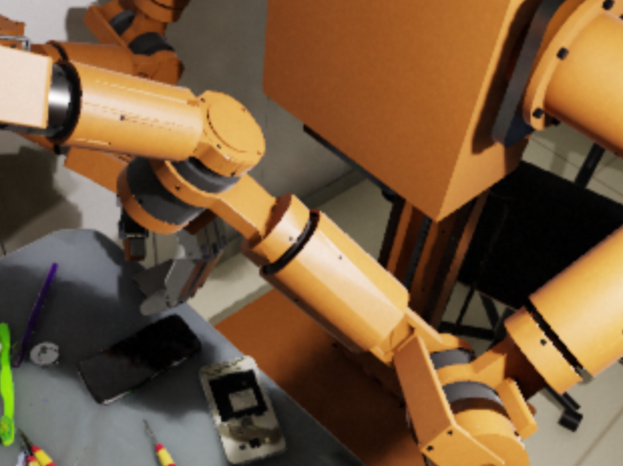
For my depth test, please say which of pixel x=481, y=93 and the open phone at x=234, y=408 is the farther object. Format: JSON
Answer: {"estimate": "open phone at x=234, y=408"}
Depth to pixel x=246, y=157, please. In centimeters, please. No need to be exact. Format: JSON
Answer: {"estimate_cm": 52}
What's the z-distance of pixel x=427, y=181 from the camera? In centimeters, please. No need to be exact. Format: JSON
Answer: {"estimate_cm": 77}
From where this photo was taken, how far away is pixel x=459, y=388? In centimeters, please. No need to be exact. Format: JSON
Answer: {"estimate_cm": 56}
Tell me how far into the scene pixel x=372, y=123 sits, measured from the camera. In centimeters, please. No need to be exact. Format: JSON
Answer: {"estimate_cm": 80}
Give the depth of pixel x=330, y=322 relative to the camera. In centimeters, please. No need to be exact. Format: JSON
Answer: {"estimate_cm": 58}
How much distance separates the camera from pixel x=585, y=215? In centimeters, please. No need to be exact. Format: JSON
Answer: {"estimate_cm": 151}
